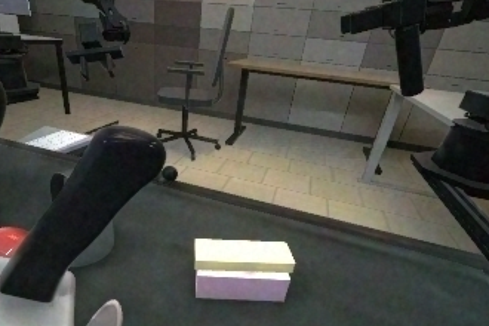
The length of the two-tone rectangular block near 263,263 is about 2.9 inches.
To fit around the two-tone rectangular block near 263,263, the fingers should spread 1.7 inches.
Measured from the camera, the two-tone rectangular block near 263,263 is 8.3 inches away.
